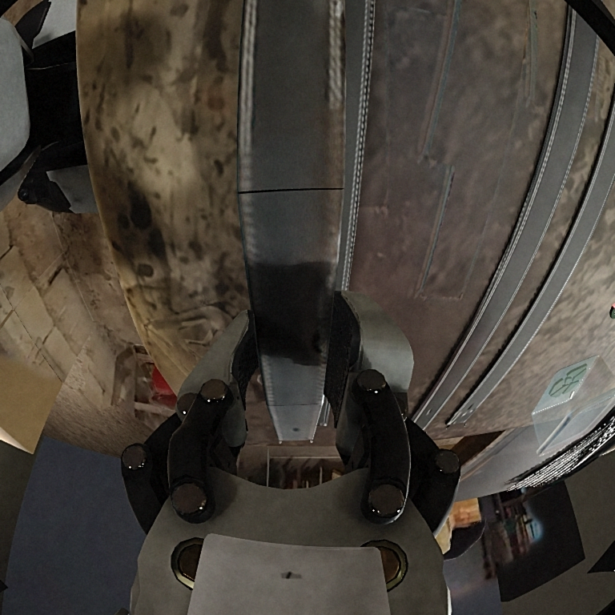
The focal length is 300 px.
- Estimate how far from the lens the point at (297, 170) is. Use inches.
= 3.5
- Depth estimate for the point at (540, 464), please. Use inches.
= 30.6
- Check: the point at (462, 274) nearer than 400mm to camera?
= yep
